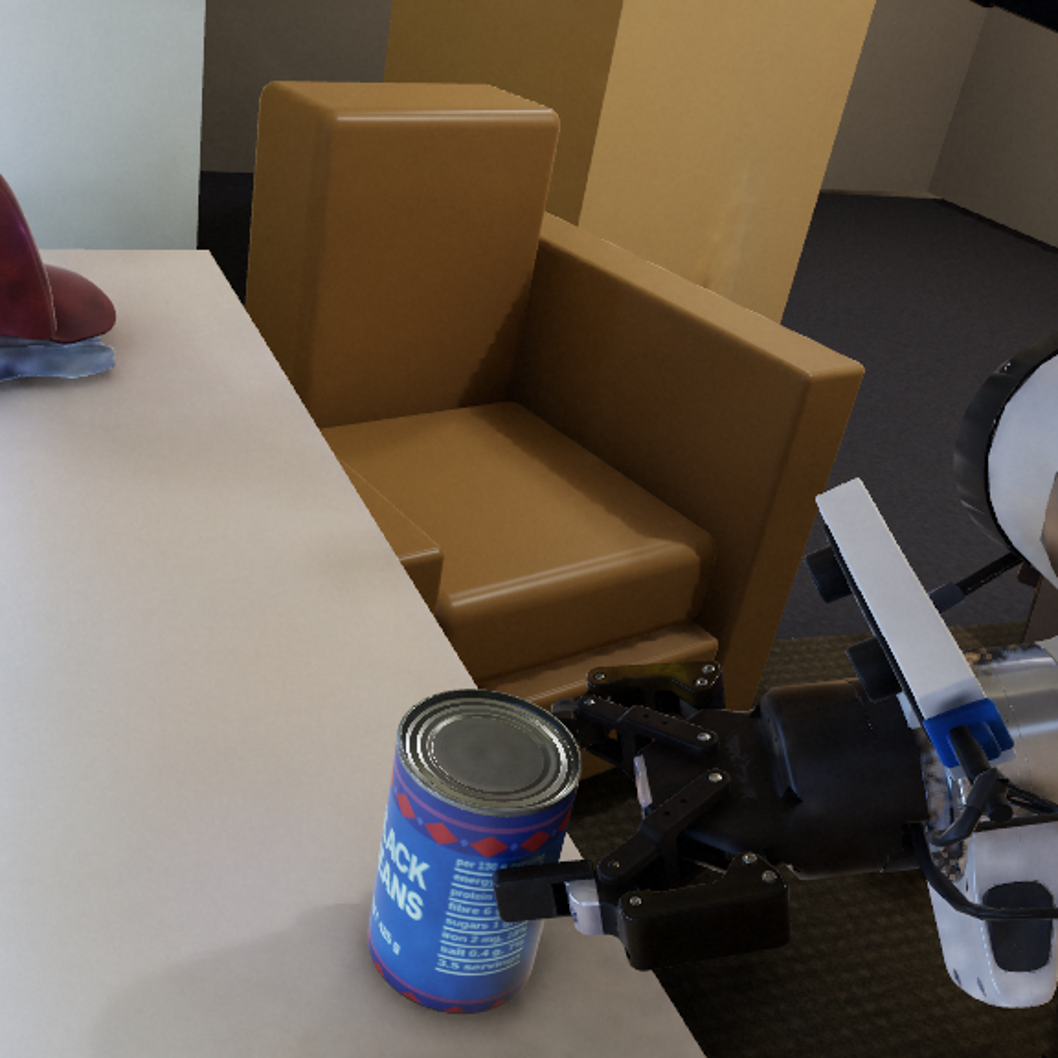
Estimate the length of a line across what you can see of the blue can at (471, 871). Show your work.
Physical span ≈ 13.3 cm
Endpoints: (450, 1013), (498, 692)
Span in pixels = √((498 − 450)² + (1013 − 692)²) = 325 px
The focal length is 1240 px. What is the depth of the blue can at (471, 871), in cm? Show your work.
Distance from the camera = focal length × physical span ÷ span in pixels = 1240 × 13.3 ÷ 325 = 50.7 cm
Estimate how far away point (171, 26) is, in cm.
121.2
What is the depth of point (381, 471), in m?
1.695
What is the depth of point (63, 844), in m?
0.573
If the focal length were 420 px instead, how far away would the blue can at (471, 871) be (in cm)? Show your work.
Distance from the camera = focal length × physical span ÷ span in pixels = 420 × 13.3 ÷ 325 = 17.2 cm
